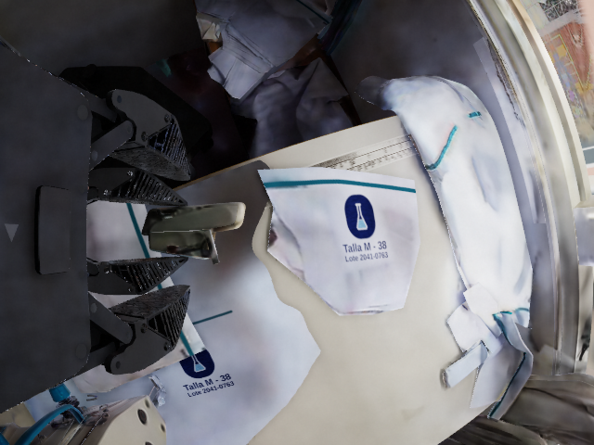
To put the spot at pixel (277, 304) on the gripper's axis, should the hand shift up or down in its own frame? Down.
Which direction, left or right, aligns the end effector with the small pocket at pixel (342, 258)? Right.
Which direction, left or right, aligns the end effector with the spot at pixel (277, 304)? Right.
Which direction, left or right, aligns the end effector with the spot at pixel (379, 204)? Right.
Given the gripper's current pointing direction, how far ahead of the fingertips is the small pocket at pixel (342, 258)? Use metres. About 0.151 m.
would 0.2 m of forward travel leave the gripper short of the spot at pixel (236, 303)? No.
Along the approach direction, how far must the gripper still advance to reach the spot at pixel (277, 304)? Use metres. About 0.131 m.
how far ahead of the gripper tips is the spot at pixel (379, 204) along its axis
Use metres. About 0.162 m.
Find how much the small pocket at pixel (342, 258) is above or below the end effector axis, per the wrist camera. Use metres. Down 0.030 m.
